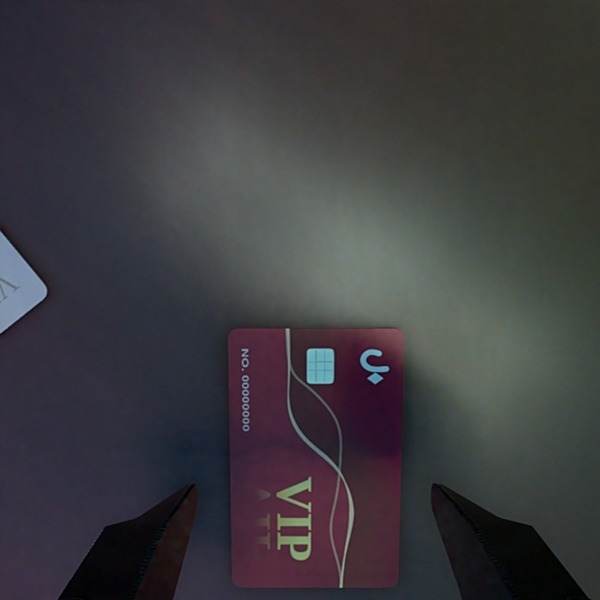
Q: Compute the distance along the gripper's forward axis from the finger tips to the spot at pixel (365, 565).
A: 0.02 meters
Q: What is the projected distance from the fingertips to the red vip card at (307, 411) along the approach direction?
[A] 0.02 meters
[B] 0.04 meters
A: [A] 0.02 meters
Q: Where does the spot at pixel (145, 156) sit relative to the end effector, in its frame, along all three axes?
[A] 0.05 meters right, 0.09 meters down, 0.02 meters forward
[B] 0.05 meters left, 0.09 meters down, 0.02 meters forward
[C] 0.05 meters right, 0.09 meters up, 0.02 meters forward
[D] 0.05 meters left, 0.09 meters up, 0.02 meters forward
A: [D] 0.05 meters left, 0.09 meters up, 0.02 meters forward
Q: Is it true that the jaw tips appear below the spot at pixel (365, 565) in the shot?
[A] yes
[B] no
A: [B] no
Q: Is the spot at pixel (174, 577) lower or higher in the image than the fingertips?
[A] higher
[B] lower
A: [B] lower
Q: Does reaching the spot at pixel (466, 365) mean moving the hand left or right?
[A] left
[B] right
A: [B] right
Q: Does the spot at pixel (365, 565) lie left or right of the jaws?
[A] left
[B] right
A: [B] right
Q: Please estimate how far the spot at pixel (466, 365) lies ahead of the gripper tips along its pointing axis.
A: 0.02 meters
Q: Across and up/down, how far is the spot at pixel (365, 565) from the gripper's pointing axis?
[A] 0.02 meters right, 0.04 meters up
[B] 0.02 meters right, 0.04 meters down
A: [B] 0.02 meters right, 0.04 meters down
